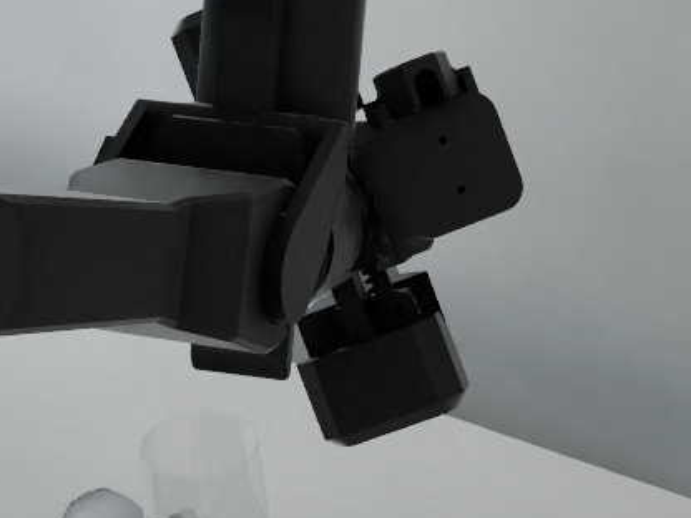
**how far away is pixel column 583, row 7 from the camera in this shot
(Unit: centimetres) Leave out the unit.**
116.6

**At what distance from the camera does pixel column 650, row 29 appear in centimetres? Leave out the unit.**
114.6

**Between pixel column 183, row 127 and pixel column 311, row 362, what's closest to the camera?**
pixel column 183, row 127

**Which one is closer to the lens, pixel column 67, row 264 or pixel column 625, row 83, in this image?**
pixel column 67, row 264

